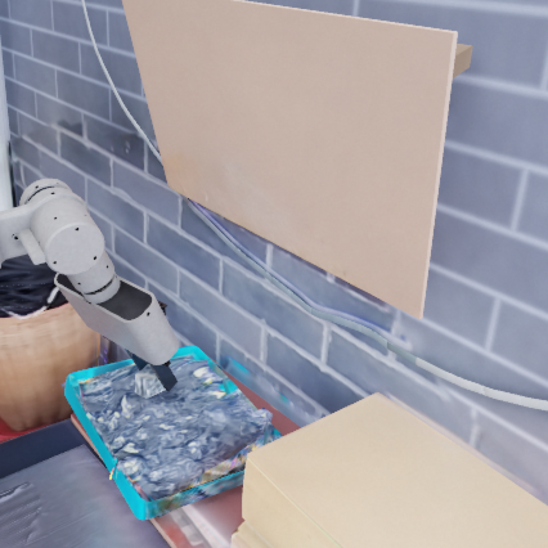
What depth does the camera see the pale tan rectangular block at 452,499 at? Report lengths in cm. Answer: 67.1
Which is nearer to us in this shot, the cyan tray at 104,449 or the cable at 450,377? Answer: cable
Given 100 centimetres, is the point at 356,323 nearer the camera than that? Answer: Yep.
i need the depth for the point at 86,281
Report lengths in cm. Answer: 78.8
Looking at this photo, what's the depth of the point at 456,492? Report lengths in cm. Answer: 68.0
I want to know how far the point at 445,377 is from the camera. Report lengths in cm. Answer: 75.5
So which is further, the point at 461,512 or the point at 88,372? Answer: point at 88,372
